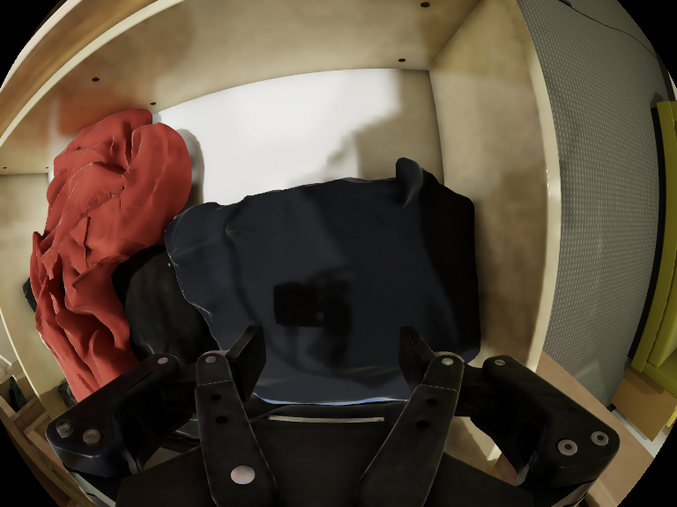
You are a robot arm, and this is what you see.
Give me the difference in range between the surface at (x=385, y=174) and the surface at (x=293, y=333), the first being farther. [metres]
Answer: 0.051 m.
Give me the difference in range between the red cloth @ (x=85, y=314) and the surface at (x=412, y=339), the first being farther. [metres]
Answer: 0.042 m.
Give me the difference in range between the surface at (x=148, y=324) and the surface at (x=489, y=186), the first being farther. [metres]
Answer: 0.027 m.
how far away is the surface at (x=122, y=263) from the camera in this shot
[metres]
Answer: 0.182 m.
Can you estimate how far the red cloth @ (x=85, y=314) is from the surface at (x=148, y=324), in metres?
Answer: 0.068 m.
